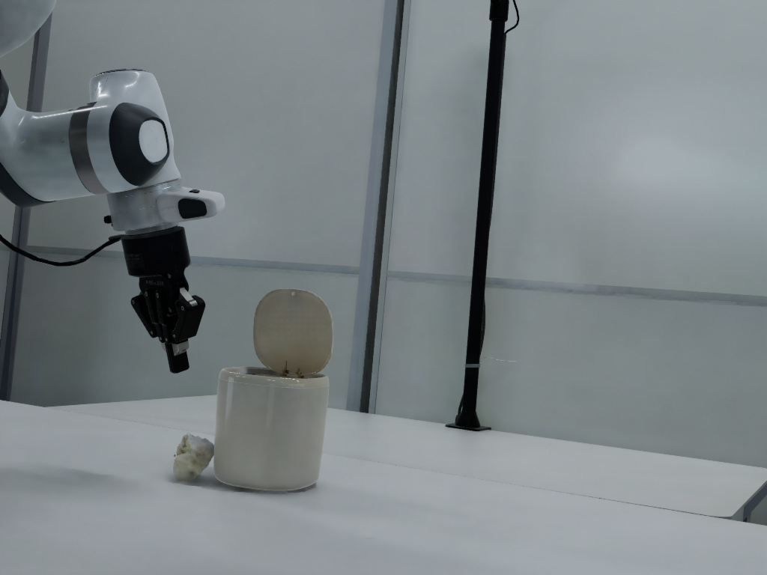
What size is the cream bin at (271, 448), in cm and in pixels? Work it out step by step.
Actual span ~ 26.8 cm
Edges: (264, 490), (282, 288)
Apparent span = sqrt((282 - 264)**2 + (490 - 288)**2) = 203 px
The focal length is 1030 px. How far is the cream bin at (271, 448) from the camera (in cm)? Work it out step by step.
Distance from the camera = focal length * actual span / apparent span = 1030 * 26.8 / 203 = 136.0 cm
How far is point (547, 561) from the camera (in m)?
1.020
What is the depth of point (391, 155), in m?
2.244
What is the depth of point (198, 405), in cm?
210.1
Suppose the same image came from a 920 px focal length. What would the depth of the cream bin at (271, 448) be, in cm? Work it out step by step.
Distance from the camera = focal length * actual span / apparent span = 920 * 26.8 / 203 = 121.5 cm
